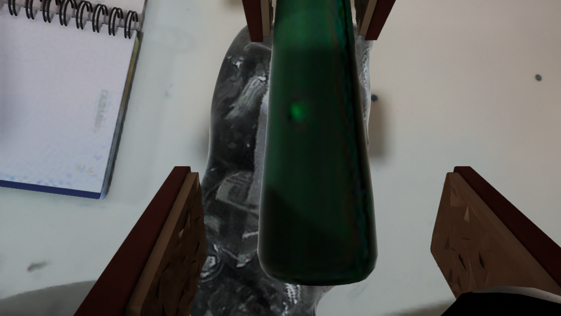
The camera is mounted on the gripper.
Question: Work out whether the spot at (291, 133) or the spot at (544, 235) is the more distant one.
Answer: The spot at (291, 133) is the more distant one.

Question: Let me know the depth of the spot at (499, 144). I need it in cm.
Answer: The spot at (499, 144) sits about 40.7 cm away.

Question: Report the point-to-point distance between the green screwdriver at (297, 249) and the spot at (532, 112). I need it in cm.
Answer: I'd say 44.5 cm.

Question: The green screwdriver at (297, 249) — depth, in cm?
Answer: 8.8 cm or so.

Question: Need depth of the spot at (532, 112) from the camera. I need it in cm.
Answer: That's 42.5 cm.

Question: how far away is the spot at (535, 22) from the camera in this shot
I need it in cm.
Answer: Roughly 45.5 cm from the viewpoint.

